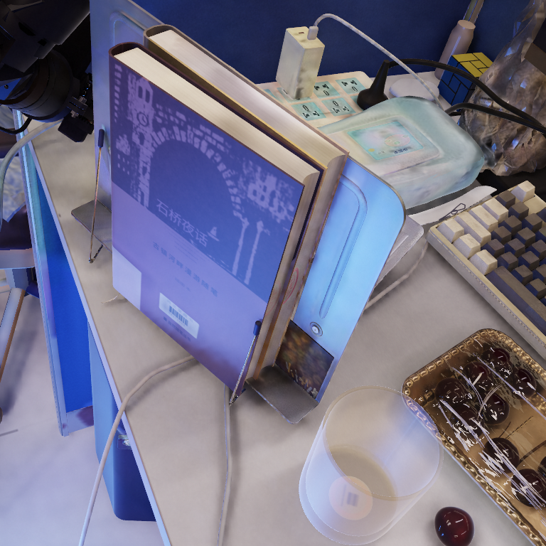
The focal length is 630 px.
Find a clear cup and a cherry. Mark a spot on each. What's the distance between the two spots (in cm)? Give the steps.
Clear cup: at (394, 441), depth: about 45.4 cm
Cherry: at (454, 519), depth: about 44.2 cm
Gap in the image plane: about 6.5 cm
Depth gap = 45.4 - 44.2 = 1.2 cm
Total distance = sqrt(gap in the image plane^2 + depth gap^2) = sqrt(6.5^2 + 1.2^2) = 6.6 cm
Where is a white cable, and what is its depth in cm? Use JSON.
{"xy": [104, 455], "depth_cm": 47.3}
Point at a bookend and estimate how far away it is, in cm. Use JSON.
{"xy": [323, 320], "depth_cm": 43.0}
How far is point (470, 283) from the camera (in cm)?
61.8
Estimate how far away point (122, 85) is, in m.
0.37
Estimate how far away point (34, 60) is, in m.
0.48
